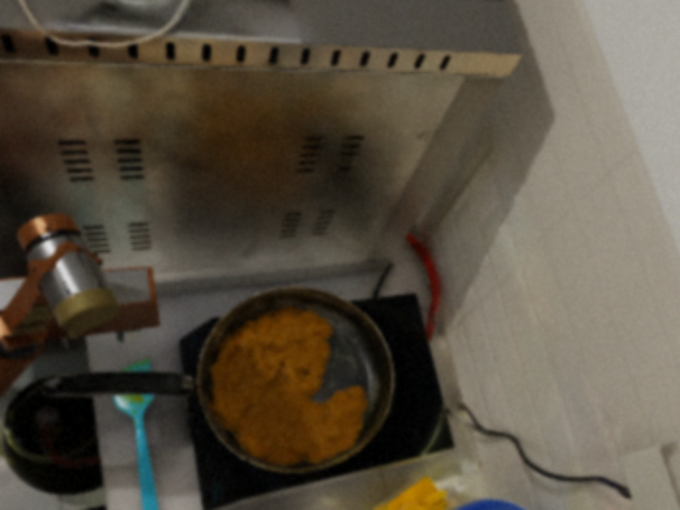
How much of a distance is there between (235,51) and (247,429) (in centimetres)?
51.7

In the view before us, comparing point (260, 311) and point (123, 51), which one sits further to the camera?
point (260, 311)

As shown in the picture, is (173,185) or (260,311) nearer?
(173,185)

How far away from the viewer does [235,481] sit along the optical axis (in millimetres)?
957

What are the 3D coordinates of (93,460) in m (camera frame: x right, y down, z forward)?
(-0.427, 0.387, 1.321)

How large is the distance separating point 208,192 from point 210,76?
223mm

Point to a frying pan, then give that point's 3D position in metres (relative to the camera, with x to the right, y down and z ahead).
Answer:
(357,359), at (0.039, 0.166, 1.026)

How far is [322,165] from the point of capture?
871mm

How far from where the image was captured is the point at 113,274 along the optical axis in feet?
2.613

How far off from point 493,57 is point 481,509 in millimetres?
623

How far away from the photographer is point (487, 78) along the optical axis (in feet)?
2.476

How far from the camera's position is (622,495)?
0.724 meters

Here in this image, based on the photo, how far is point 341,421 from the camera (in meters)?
0.972

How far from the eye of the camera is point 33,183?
809mm

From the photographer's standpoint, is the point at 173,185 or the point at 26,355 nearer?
the point at 26,355

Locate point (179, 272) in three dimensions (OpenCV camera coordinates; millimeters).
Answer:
(-226, 33, 1091)

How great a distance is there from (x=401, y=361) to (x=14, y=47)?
66.3 cm

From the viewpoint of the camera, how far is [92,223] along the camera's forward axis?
0.910 m
